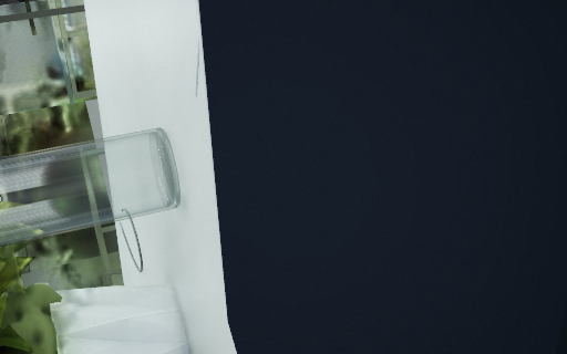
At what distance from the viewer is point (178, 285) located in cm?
66.3

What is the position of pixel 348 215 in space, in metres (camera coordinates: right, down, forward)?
(0.011, 0.006, 0.112)

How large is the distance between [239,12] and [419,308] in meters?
0.101

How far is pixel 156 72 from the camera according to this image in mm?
505

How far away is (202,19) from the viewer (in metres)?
0.229

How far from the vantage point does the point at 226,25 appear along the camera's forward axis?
0.188 meters

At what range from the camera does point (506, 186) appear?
0.209ft

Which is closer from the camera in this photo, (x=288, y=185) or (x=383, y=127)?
(x=383, y=127)

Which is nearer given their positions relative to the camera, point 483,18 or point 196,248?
point 483,18

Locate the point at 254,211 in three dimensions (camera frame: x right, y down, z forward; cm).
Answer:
(-0.8, 1.0, 19.6)

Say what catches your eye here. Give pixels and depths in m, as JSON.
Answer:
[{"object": "clear glass bottle", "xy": [73, 179], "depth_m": 0.477}]

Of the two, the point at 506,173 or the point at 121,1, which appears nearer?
the point at 506,173

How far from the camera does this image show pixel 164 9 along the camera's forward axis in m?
0.419

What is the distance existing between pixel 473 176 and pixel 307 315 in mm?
90

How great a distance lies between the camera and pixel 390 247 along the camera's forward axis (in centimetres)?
9.6

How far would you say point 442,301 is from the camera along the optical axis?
0.082m

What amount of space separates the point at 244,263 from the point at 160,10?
25.3 cm

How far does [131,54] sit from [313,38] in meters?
0.551
